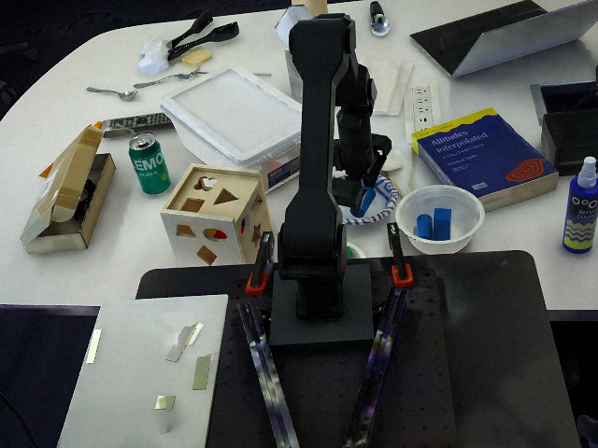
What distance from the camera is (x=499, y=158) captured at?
1438 mm

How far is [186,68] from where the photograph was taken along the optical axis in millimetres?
1952

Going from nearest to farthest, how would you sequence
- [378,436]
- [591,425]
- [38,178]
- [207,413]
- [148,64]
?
1. [378,436]
2. [207,413]
3. [591,425]
4. [38,178]
5. [148,64]

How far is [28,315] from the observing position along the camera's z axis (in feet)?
7.938

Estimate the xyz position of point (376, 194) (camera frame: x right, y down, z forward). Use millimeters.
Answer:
(151, -58, 1465)

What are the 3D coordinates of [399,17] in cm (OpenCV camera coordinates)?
(26.9, -55.5, 200.0)

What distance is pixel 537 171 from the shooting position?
1395 millimetres

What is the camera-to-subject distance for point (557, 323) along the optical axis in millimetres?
1354

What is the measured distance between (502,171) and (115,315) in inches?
29.87

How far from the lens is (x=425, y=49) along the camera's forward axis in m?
1.832

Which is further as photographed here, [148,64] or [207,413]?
[148,64]

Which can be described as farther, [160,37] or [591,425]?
[160,37]

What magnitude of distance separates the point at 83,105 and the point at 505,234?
1109mm

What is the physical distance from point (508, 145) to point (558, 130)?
96 millimetres

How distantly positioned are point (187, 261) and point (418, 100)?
673 millimetres

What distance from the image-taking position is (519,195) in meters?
1.392

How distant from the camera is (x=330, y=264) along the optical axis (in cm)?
99.7
